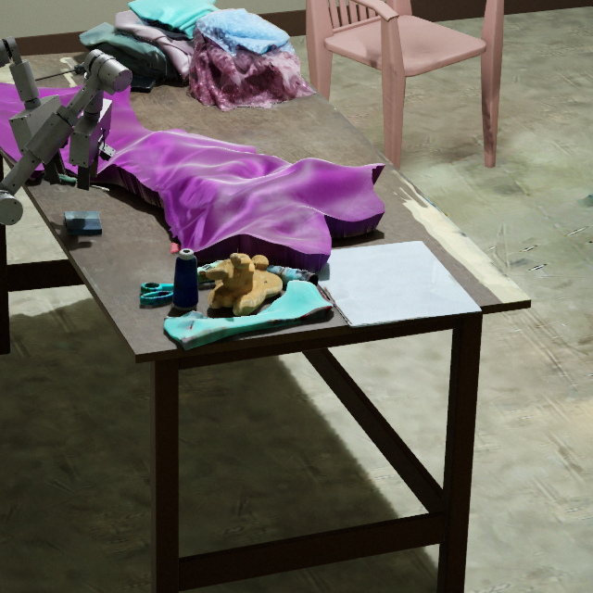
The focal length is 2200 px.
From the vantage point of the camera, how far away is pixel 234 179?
15.906ft

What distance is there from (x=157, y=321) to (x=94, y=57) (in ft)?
1.943

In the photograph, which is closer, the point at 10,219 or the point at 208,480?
the point at 10,219

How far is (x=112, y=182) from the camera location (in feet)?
16.432

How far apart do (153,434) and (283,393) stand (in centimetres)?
138.4

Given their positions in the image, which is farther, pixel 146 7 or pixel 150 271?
pixel 146 7

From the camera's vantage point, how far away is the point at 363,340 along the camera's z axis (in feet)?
14.876

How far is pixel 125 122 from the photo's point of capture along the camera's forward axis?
5307 millimetres

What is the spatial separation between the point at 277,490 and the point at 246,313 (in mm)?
1060

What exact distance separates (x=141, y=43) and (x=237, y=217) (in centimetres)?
104.9

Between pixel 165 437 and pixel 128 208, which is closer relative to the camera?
pixel 165 437

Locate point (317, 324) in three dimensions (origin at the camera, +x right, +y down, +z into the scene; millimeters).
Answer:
(42, 57, 4399)

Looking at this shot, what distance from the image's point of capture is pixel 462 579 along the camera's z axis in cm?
488.2

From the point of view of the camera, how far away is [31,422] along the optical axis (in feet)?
18.517

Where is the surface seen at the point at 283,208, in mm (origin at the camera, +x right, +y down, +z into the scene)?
(-27, -190, 4715)

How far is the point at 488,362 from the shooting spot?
6.001m

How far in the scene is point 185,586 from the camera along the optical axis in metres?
4.640
